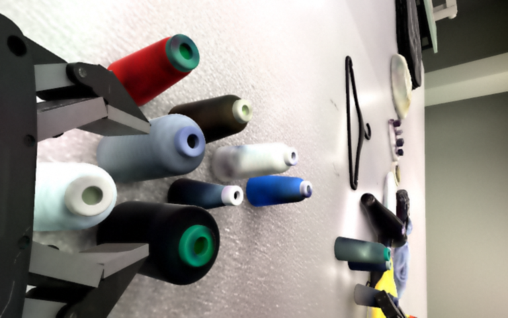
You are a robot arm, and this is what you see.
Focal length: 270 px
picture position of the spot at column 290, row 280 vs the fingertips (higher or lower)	Lower
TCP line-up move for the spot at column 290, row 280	Right: 0.096 meters and down: 0.169 meters
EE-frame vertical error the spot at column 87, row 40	Up: 0.139 meters
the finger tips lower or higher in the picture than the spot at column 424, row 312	Higher
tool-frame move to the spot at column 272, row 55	Right: 0.066 meters, up: 0.240 meters and forward: 0.332 meters
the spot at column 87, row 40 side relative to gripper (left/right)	Left
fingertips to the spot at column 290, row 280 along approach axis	0.355 meters
